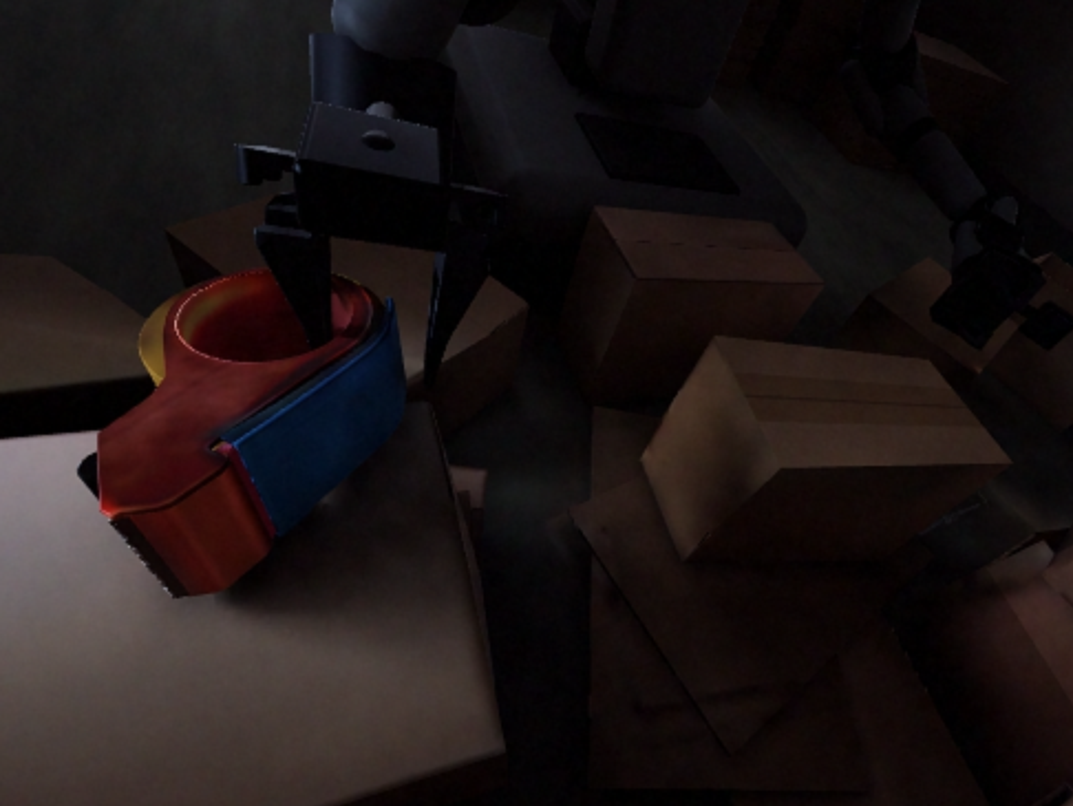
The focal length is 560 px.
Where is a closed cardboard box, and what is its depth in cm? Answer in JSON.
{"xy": [729, 270], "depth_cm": 60.8}
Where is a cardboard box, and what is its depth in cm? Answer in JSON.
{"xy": [765, 493], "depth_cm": 43.9}
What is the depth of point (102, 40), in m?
0.83
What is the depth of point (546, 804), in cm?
42.2
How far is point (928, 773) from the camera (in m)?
0.51
